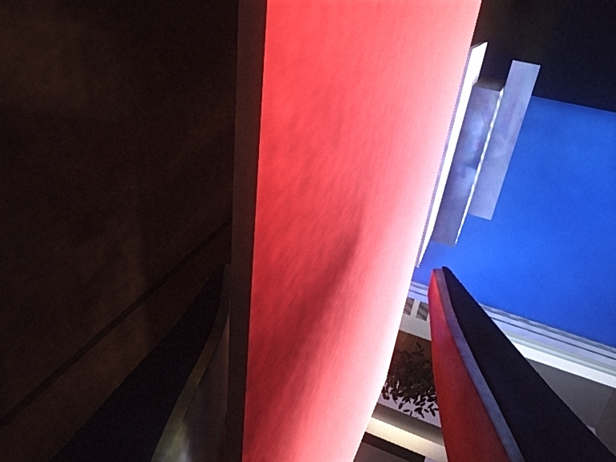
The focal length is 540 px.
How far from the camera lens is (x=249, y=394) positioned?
6.7 centimetres

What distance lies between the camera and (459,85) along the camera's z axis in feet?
0.634

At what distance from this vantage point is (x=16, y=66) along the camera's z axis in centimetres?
9.7

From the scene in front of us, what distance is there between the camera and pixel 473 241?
76.2 centimetres

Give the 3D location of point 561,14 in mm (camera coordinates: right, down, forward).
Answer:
(218, -187, 465)

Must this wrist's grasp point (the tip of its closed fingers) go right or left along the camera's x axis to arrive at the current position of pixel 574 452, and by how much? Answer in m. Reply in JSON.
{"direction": "right", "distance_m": 0.028}

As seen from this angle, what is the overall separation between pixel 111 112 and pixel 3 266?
41mm

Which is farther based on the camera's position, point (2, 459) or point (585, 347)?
point (585, 347)

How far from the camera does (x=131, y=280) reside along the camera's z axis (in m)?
0.152

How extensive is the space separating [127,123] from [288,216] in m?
0.084

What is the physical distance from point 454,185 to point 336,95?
456 mm

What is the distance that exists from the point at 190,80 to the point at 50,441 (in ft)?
0.322

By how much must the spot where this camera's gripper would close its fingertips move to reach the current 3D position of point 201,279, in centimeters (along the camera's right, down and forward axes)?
(-4.0, 0.6, 8.0)

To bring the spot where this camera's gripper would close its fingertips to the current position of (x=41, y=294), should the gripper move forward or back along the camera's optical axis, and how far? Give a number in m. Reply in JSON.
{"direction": "forward", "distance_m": 0.019}

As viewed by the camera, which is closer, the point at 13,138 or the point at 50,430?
the point at 13,138

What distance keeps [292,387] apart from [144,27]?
9.0 cm

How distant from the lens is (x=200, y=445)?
0.261 ft

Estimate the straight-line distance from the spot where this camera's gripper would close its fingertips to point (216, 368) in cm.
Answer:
2.8

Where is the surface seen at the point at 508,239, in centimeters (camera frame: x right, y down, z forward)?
(27.6, 1.2, 74.3)

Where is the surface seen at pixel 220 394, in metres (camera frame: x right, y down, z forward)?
(-0.014, 0.026, 0.087)

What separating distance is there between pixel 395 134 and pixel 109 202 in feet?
0.236

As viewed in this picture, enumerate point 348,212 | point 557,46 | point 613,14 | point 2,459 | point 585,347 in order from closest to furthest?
point 348,212 < point 2,459 < point 613,14 < point 557,46 < point 585,347

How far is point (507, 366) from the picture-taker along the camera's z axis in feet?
0.254

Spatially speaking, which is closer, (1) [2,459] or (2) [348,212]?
(2) [348,212]

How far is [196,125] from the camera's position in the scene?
0.160 metres

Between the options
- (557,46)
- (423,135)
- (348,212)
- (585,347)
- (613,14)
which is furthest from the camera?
(585,347)

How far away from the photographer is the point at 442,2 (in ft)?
0.370
